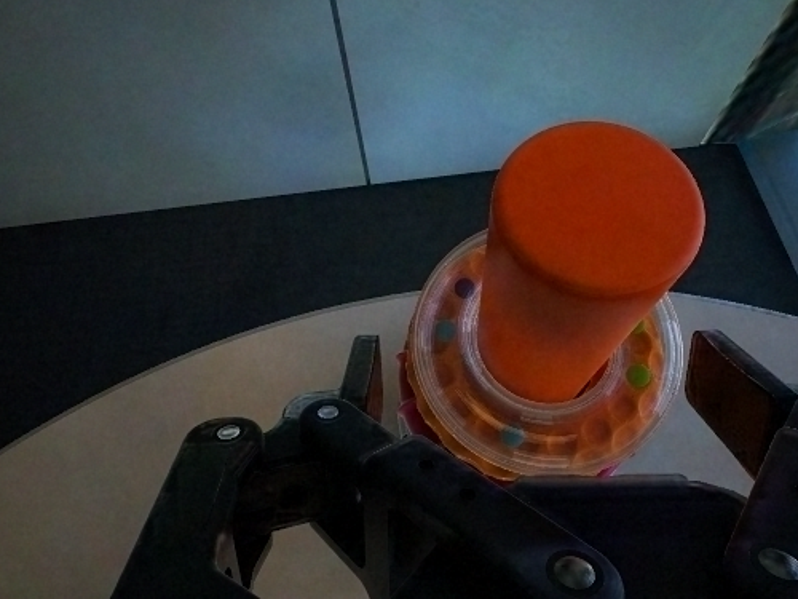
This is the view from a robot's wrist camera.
**Could you estimate how far the surface at [324, 342] is from the camera?
Options: 303 mm | 470 mm**
303 mm

**Shift the hand to face the surface at [324, 342]: how much over and up or down?
Options: right by 83 mm, up by 59 mm | left by 83 mm, down by 59 mm | left by 83 mm, up by 59 mm | right by 83 mm, down by 59 mm**
left by 83 mm, down by 59 mm

**Which direction and how far sideways to align the fingertips with the surface at [401, 347]?
Options: right by 42 mm | left by 42 mm**
left by 42 mm

**Must the end effector translate rightward to align with the surface at [781, 339]?
Options: Yes | No**
Yes

**Does the robot need to move its hand up or down, as its camera sees things, to point at the surface at [401, 347]?
Options: up | down**
down

**In gripper-forward terms, how far away is the surface at [401, 347] from the tips?
Options: 116 mm | 879 mm | 447 mm | 228 mm**
116 mm

**How far must you still advance to be level with the surface at [781, 339]?
Options: 28 mm | 57 mm | 114 mm | 14 mm**
114 mm

